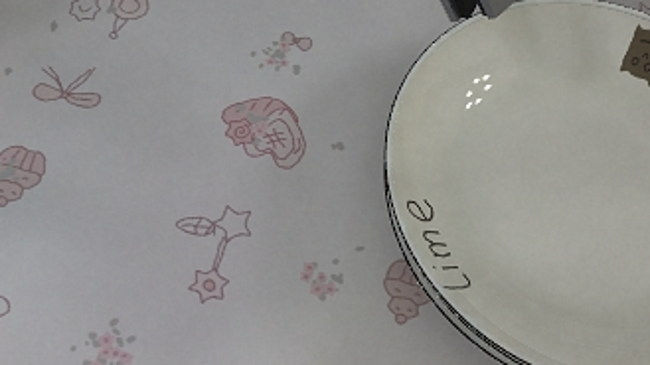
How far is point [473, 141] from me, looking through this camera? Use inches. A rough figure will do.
19
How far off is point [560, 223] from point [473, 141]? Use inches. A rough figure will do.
2
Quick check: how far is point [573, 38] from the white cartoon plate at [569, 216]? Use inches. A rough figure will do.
4
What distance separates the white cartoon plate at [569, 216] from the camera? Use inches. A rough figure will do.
18
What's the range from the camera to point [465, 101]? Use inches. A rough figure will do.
19
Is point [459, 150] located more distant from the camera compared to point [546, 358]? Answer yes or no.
yes
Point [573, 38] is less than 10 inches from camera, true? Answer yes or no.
no
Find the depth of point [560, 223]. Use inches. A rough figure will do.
18
